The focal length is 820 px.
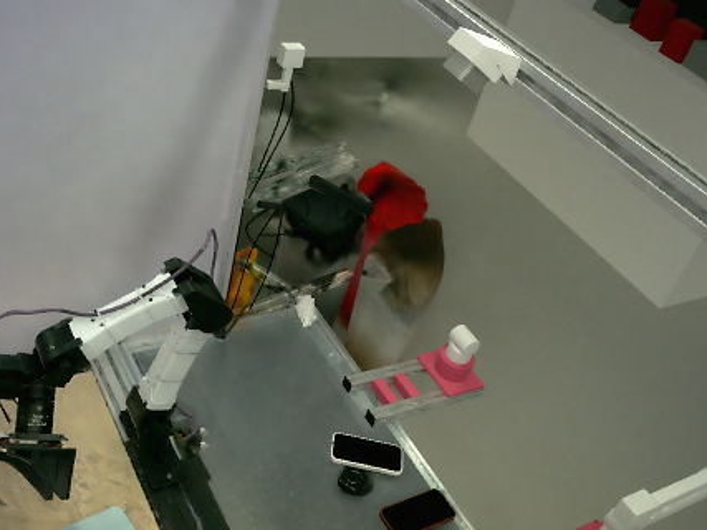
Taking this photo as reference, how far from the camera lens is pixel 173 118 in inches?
60.41

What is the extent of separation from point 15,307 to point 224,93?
1.924 ft

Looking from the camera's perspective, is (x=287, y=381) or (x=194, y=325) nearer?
(x=194, y=325)

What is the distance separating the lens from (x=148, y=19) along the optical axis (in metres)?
1.386

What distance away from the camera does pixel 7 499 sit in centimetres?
145.9

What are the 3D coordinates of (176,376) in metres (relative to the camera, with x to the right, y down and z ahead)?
(-0.318, 0.201, 1.483)

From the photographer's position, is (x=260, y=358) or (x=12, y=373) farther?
(x=260, y=358)

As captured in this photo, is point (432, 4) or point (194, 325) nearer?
point (432, 4)

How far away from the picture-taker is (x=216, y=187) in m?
1.693

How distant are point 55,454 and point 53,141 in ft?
1.751

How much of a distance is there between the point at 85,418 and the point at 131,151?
1.763ft

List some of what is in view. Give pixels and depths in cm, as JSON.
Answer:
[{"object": "dark phone", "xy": [423, 514], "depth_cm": 162.9}]

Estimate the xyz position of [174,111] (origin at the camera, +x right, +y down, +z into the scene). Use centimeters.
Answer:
(-33.0, -28.3, 152.7)

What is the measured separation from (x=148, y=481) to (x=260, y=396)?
0.323 m

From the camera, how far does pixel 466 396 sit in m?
1.941

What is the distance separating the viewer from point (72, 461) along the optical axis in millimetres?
1299

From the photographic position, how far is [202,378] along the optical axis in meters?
1.788

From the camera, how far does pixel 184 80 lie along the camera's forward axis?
4.908 ft
